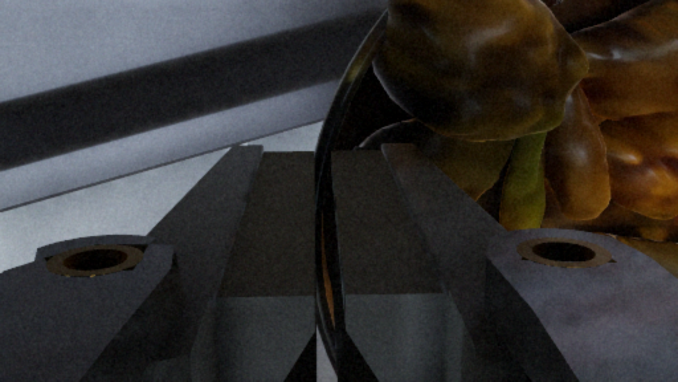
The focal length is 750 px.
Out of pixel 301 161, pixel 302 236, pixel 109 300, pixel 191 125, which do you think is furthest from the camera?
pixel 191 125

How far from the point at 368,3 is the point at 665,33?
0.087 m

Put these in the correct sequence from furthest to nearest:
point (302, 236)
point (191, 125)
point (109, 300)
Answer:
point (191, 125), point (302, 236), point (109, 300)

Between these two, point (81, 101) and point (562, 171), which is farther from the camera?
point (81, 101)

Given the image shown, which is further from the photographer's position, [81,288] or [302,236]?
[302,236]

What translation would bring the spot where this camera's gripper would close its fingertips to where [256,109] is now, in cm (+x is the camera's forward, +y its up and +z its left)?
(5.8, 2.3, 1.6)

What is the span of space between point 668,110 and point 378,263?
0.268 ft

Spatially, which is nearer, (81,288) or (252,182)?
(81,288)

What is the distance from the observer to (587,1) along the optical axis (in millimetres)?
127

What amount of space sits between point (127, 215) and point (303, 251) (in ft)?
0.420

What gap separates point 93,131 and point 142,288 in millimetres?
128

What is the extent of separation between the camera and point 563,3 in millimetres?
126

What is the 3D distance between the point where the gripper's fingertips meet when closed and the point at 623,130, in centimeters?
5.7

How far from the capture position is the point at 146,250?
5.0cm

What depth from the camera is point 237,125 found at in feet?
0.555

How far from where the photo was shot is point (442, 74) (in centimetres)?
10.4

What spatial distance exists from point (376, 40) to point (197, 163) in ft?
0.295

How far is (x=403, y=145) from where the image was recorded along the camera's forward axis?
110 millimetres

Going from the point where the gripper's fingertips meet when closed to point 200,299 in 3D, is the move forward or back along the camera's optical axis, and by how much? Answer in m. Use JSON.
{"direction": "back", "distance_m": 0.058}

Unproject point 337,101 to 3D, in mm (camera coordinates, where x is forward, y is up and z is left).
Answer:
(110, 13, 0)

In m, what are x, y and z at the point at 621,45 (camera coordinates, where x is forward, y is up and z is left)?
(0.117, 0.023, -0.044)

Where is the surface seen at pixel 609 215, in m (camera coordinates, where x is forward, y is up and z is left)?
(0.136, -0.004, -0.049)

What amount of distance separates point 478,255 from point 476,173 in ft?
0.186

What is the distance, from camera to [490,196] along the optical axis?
0.430ft

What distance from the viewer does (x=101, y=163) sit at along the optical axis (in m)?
0.163

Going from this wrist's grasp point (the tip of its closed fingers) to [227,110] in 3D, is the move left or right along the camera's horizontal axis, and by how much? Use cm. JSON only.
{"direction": "left", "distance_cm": 2.3}

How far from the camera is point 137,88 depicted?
17.2cm
